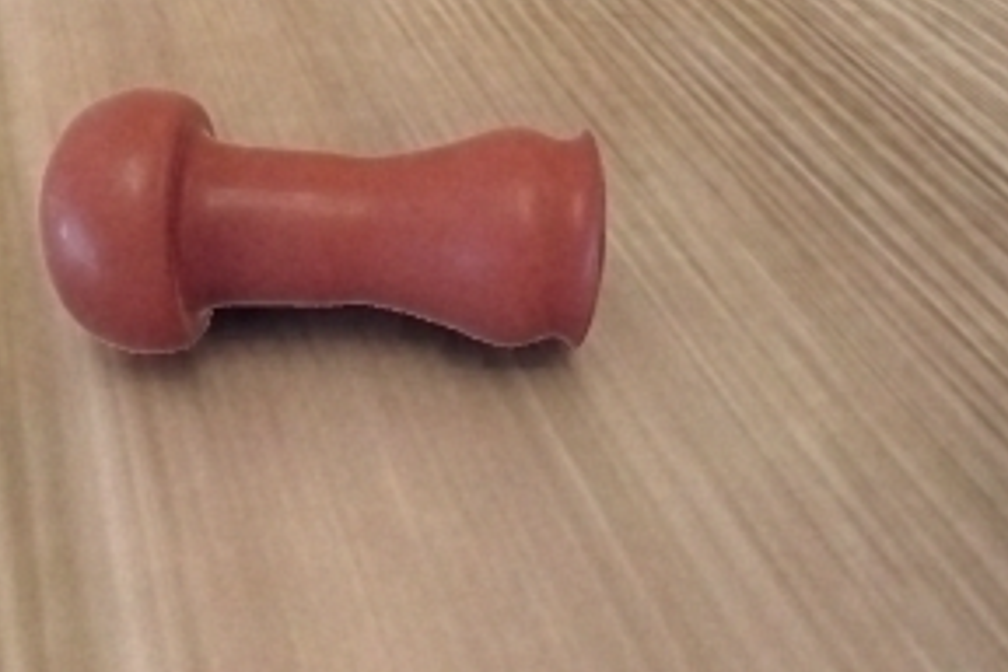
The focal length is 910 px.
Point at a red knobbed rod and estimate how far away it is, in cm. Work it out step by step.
Pixel: (470, 236)
Edge pixels: (39, 220), (605, 220)
Span in the image = 605 − 39 = 566 px
Physical span ≈ 5.4 cm
Depth = focal length × physical span ÷ span in the image = 910 × 5.4 ÷ 566 = 8.7 cm
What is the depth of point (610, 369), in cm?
10.5
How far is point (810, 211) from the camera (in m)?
0.124
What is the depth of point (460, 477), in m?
0.094
